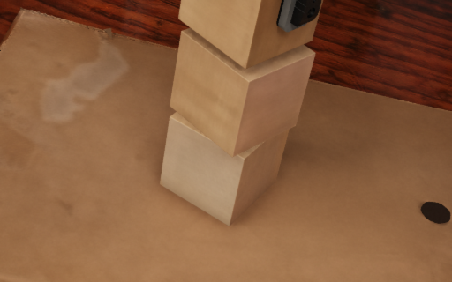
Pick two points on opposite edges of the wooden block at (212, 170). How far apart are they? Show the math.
True span ≈ 8.3 cm
Edge pixels: (162, 163), (276, 180)
Apparent span = √((276 − 162)² + (180 − 163)²) = 115 px
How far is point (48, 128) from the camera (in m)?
0.616
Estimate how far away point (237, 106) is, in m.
0.509
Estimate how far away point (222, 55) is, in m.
0.510
